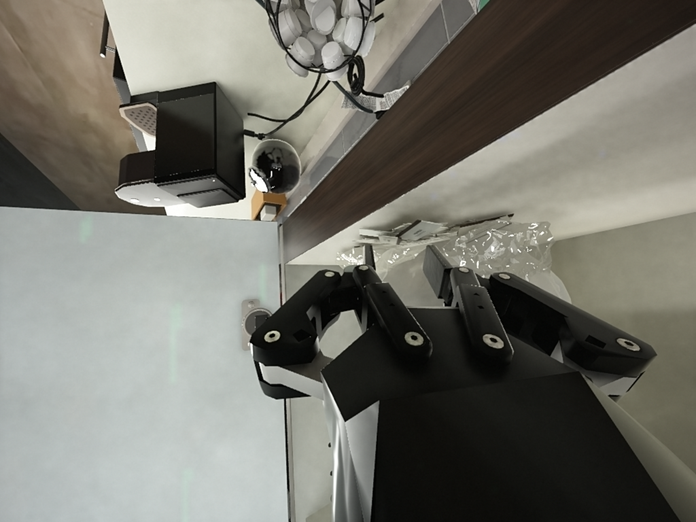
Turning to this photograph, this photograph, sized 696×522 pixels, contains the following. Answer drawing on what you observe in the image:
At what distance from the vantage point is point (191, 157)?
2.213ft

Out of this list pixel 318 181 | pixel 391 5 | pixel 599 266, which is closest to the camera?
pixel 599 266

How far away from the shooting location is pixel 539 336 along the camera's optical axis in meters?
0.107

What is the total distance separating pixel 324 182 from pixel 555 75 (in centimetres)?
16.5

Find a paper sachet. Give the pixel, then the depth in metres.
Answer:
[414, 234], 0.166 metres

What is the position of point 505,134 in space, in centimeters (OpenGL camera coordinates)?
(6.0, 4.8, -8.8)

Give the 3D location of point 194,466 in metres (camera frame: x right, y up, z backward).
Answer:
(-0.150, -0.200, -0.224)

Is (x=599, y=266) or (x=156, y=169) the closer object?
(x=599, y=266)

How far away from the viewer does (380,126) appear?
0.148 meters

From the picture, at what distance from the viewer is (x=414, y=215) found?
167 mm

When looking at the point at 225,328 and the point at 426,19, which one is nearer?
the point at 225,328

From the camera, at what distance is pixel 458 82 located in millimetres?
103

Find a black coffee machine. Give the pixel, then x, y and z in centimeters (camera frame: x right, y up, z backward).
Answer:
[201,166], at (-42.4, 27.2, -66.6)

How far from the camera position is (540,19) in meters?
0.079

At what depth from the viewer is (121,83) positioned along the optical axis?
2.444 feet

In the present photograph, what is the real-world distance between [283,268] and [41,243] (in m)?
0.221

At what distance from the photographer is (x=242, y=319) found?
263 mm

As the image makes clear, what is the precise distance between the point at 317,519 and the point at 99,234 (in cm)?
38.6

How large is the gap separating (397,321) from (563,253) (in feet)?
1.175
